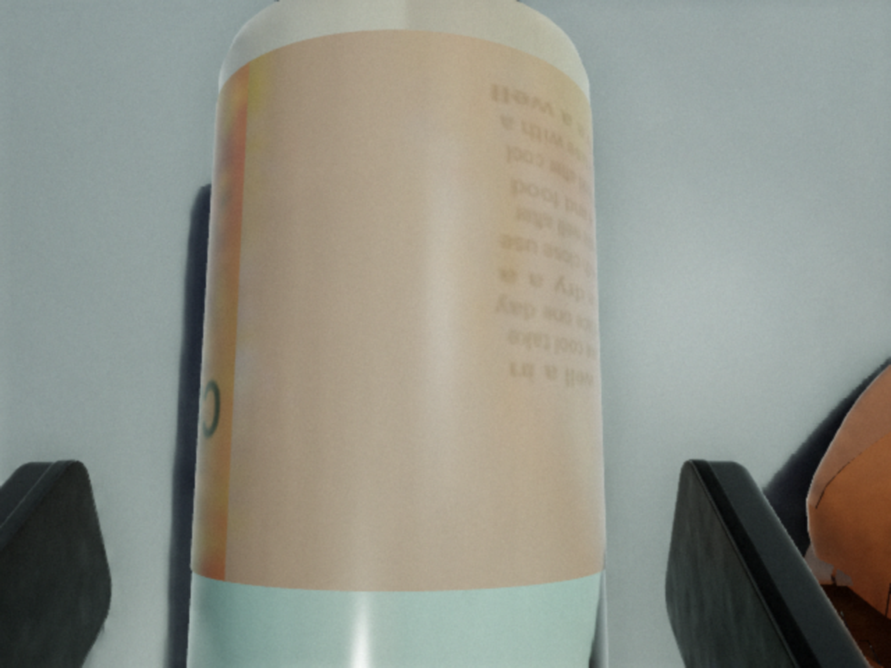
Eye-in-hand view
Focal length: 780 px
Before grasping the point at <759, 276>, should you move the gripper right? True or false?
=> True
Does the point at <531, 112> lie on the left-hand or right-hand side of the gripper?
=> Right
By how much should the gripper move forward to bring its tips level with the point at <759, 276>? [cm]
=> About 4.7 cm
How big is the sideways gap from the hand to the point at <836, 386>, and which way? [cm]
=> Right: 7.2 cm
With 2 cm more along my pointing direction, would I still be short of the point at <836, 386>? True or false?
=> True
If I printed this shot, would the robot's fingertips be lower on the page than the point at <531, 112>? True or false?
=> True
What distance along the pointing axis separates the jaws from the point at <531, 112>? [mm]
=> About 11 mm
